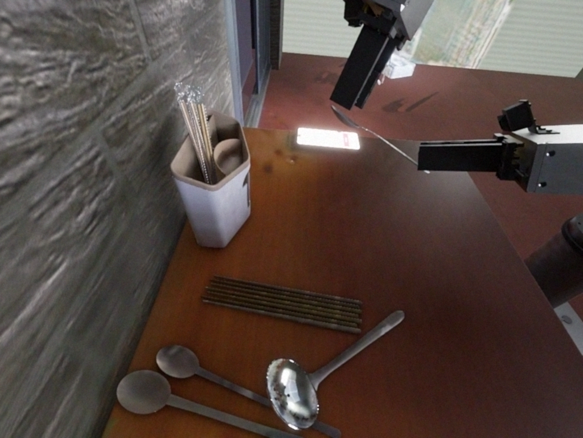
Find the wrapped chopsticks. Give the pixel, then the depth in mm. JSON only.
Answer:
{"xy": [181, 102], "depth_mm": 363}

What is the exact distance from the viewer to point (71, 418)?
26.8 cm

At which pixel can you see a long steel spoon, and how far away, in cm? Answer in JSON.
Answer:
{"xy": [139, 389], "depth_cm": 31.2}

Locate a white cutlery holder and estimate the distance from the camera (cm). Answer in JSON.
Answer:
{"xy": [212, 220], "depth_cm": 39.5}

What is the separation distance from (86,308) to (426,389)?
396mm

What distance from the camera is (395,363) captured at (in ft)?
1.151

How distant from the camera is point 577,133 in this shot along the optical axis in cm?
26.0

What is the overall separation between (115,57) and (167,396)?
374 millimetres

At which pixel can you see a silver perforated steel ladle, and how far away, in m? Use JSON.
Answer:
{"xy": [290, 372], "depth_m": 0.330}

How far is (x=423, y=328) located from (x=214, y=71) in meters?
0.677

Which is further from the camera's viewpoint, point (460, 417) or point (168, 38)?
point (168, 38)

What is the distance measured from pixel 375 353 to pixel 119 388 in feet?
1.009

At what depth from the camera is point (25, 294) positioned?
21.0 cm

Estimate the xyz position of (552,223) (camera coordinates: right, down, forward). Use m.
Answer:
(1.573, 0.026, 1.644)

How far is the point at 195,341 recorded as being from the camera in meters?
0.352

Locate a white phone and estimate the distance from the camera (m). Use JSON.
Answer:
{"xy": [312, 136], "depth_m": 0.682}

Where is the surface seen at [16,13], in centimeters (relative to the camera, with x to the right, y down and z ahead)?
(-18.9, -14.1, 18.8)

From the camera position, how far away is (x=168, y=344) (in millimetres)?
348

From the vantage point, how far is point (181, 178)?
0.336 m

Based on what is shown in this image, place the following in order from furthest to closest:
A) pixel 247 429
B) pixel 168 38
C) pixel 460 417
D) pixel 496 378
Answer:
1. pixel 168 38
2. pixel 496 378
3. pixel 460 417
4. pixel 247 429

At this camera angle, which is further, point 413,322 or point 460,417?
point 413,322

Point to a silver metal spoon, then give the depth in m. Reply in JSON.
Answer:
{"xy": [346, 121], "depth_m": 0.345}

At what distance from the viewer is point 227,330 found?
1.196 ft
